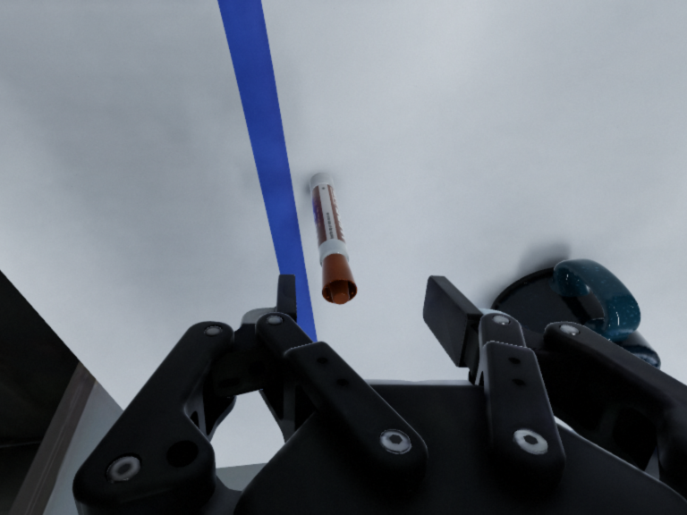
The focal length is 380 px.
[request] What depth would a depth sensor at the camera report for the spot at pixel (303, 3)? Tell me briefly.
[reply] Close to 21.1 cm.
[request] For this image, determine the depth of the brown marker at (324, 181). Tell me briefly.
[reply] The depth is 27.0 cm.
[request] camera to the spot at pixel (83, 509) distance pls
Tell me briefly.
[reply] The camera is 5.9 cm from the spot at pixel (83, 509).
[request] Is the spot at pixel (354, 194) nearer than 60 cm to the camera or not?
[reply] Yes.
